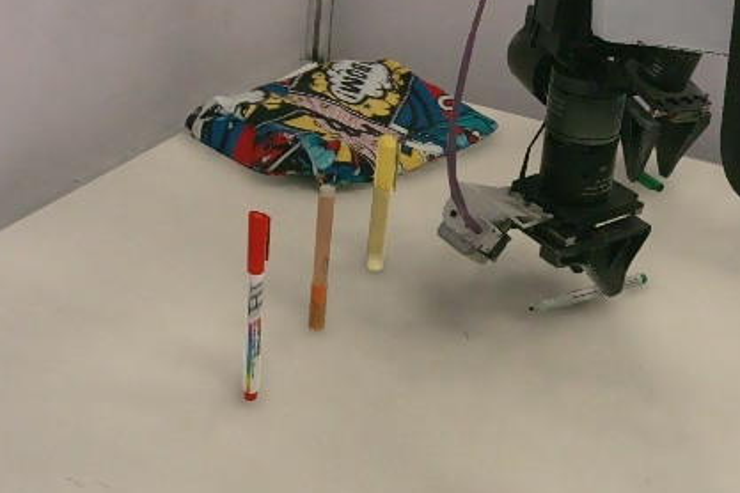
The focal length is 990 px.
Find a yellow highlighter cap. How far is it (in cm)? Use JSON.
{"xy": [382, 167], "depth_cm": 80.2}
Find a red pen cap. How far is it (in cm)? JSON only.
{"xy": [259, 238], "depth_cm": 61.4}
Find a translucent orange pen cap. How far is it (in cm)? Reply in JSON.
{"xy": [314, 305], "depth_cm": 74.9}
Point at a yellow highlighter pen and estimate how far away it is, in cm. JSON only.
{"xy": [375, 261], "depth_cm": 84.5}
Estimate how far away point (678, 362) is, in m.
0.79
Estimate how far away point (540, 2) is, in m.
0.70
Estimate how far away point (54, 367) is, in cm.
67.8
